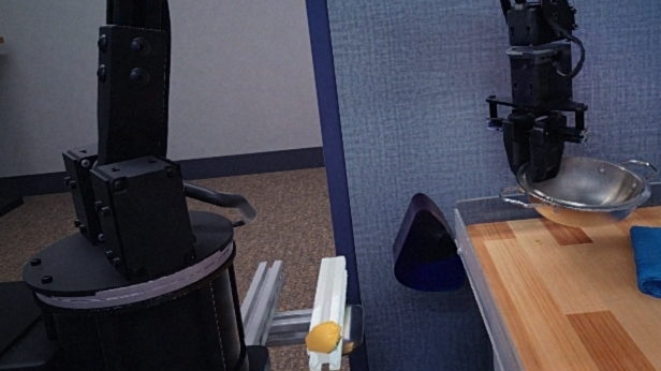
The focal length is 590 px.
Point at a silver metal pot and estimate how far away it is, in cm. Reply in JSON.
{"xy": [576, 184], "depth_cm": 49.8}
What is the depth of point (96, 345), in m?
0.266
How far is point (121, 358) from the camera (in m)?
0.265
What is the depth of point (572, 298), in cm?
40.9
